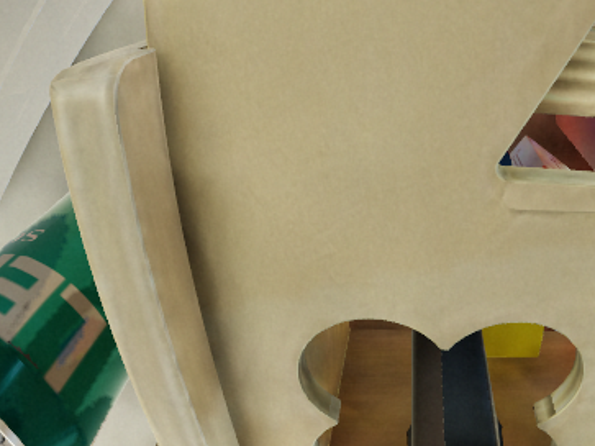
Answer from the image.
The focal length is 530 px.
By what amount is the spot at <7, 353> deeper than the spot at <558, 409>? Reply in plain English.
Along the viewing axis, the spot at <7, 353> lies beyond the spot at <558, 409> by 5.9 cm.
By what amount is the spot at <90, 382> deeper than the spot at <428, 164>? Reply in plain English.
Along the viewing axis, the spot at <90, 382> lies beyond the spot at <428, 164> by 9.0 cm.
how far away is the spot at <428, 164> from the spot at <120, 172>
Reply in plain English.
The distance of the spot at <120, 172> from the spot at <428, 164> is about 3.1 cm.
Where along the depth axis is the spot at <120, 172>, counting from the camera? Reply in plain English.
Judging by eye, the spot at <120, 172> is 5.0 cm from the camera.
